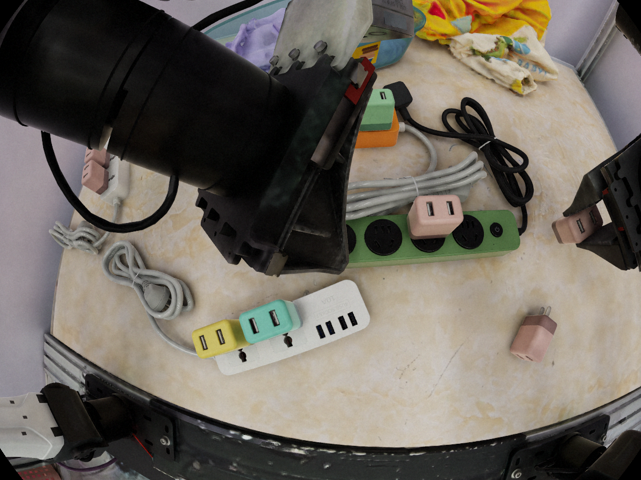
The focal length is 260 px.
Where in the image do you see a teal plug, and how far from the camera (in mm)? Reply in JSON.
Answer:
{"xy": [275, 324], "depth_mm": 195}

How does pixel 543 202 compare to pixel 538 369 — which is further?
pixel 543 202

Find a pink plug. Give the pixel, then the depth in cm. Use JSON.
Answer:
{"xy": [528, 338], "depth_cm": 19.7}

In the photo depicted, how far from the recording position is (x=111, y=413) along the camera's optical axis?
0.206m

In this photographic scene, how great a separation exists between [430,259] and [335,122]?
0.643ft

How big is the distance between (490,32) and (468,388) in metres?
0.569

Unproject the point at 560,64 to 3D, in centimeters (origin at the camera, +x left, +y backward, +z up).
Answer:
(-57.6, -33.7, 42.3)

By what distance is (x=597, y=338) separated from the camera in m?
0.196

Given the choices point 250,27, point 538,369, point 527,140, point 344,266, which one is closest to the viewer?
point 344,266

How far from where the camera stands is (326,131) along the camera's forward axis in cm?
9.3

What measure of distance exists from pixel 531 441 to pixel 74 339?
706 mm

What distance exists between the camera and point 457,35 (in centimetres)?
31.3

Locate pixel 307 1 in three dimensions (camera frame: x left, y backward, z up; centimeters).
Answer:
(0.6, -9.2, 11.8)

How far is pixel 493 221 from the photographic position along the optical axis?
23.7 centimetres

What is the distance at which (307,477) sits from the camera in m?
0.210

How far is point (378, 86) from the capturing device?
0.346 meters

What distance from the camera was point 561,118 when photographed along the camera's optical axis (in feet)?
0.967

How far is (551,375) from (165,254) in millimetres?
521

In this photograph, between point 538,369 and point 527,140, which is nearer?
point 538,369
